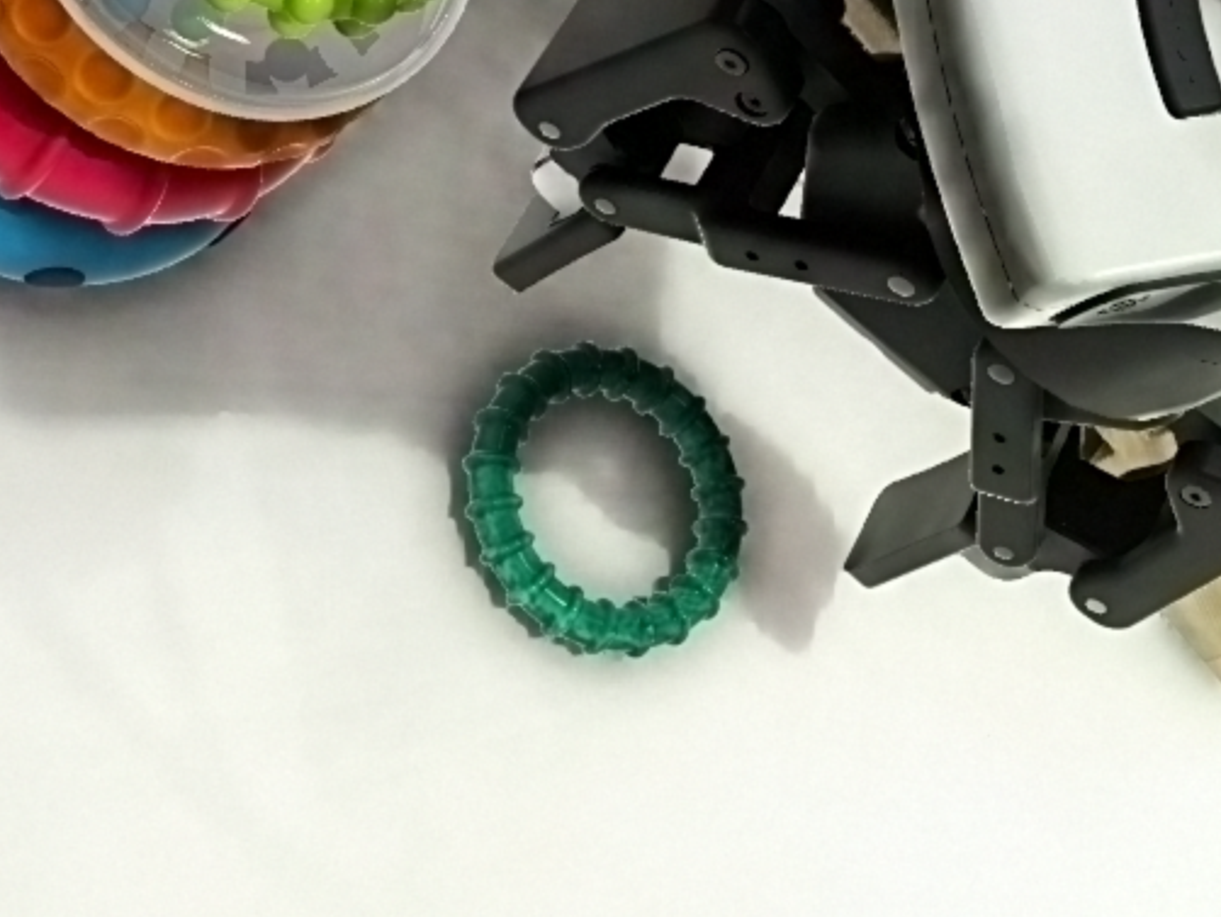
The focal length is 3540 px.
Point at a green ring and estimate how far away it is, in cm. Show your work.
Position in the image: (536, 580)
Opposite edges: (556, 353), (654, 646)
Apparent size = sqrt((654 - 556)**2 + (646 - 353)**2) = 309 px
Real size ~ 6.1 cm
Depth = focal length * real size / apparent size = 3540 * 6.1 / 309 = 69.9 cm
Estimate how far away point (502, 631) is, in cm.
68.3
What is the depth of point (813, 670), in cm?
72.7
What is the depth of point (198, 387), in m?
0.659
